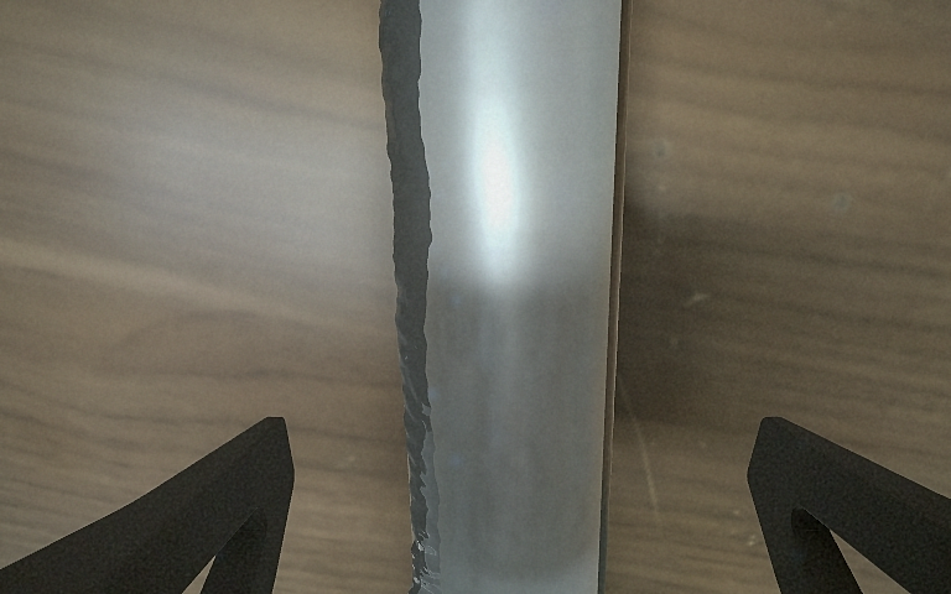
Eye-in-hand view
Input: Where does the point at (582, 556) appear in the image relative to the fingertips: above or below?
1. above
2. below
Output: 2
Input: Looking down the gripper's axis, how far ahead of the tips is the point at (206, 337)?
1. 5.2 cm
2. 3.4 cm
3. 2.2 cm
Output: 1
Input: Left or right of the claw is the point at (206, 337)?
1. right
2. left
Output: 2
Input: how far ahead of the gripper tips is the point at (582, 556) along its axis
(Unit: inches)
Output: 0.2 in.
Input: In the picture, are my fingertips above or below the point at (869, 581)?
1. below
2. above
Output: 2
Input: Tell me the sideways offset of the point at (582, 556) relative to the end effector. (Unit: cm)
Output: 1.4 cm to the right.
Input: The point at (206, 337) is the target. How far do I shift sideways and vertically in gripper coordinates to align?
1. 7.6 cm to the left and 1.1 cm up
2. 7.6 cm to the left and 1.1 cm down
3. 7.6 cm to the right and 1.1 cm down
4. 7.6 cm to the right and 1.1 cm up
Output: 2
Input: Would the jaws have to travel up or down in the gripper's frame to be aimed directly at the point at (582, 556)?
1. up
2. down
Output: 2
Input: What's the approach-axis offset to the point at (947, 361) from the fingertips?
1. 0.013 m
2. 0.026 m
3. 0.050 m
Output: 3
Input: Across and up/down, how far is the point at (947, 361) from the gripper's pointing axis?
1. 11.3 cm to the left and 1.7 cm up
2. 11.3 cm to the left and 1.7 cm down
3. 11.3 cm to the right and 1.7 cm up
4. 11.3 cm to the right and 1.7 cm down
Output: 4
